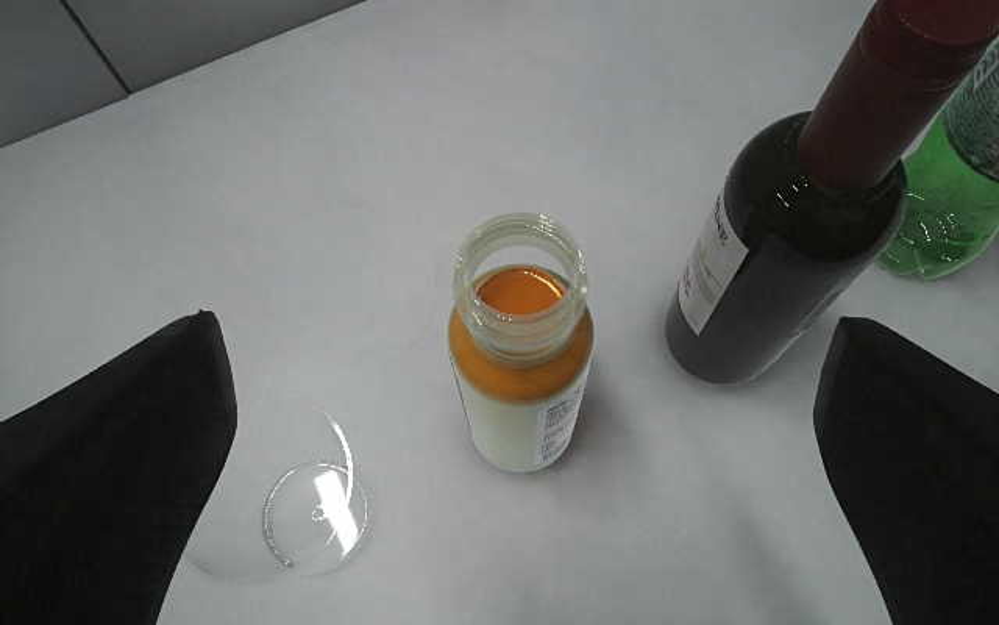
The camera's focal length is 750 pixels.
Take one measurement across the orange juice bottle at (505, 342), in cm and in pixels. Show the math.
True size ~ 5.1 cm
Endpoints: (448, 342), (594, 342)
Size in the image = 594 - 448 = 146 px
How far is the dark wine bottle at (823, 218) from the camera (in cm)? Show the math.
True size ~ 5.9 cm
Endpoints: (727, 173), (886, 248)
Size in the image = sqrt((886 - 727)**2 + (248 - 173)**2) = 176 px
Distance from the camera = focal length * true size / size in the image = 750 * 5.9 / 176 = 25.1 cm
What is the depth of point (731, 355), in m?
0.35
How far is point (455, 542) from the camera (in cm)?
36.7
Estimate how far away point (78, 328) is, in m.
0.41
